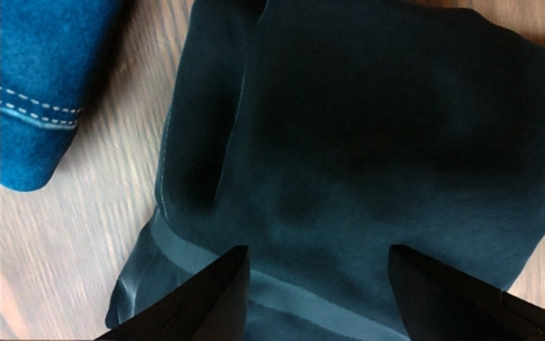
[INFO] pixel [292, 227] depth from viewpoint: 0.142 metres.
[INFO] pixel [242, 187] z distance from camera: 0.138 metres.
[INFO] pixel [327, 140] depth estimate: 0.136 metres.
